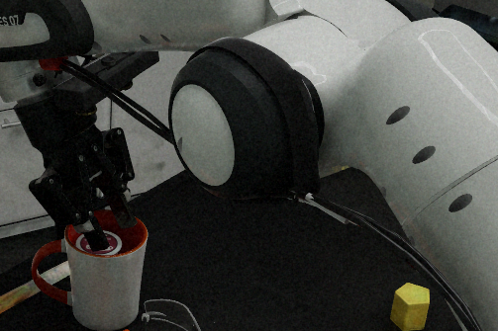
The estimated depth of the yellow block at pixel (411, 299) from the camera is one hundred twenty-seven centimetres.
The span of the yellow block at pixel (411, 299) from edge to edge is four centimetres.
